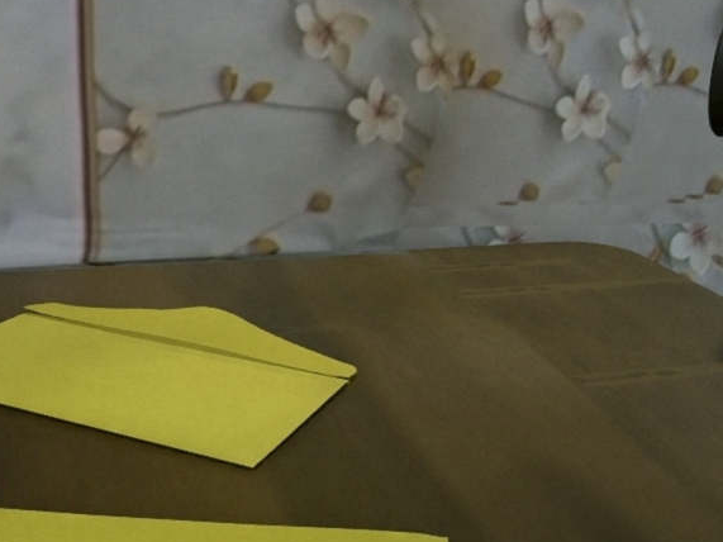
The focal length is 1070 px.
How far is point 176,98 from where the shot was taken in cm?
77.8

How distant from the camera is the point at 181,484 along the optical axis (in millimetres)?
468

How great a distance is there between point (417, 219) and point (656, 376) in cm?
28.2

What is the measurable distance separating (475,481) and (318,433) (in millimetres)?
84

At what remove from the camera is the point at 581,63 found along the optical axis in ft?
2.838

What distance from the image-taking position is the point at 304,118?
0.800 m

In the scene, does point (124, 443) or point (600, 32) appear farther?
point (600, 32)

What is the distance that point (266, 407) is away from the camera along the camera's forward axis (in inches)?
21.11

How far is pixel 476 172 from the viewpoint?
2.808ft

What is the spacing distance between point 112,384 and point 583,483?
0.243 meters

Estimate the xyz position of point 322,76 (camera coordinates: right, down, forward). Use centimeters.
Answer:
(-2.9, -14.5, 79.6)

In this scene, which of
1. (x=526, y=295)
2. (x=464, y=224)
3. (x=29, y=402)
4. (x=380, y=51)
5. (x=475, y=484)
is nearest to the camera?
(x=475, y=484)

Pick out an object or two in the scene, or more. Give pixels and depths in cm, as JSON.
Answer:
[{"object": "yellow envelope", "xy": [60, 372], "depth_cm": 56.5}]

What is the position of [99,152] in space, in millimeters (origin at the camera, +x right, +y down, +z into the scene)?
(-190, -86, 765)

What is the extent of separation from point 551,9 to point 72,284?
42.6 cm

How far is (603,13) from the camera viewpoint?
86.1cm

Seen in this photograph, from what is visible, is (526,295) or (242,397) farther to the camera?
(526,295)

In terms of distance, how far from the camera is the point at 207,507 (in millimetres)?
451
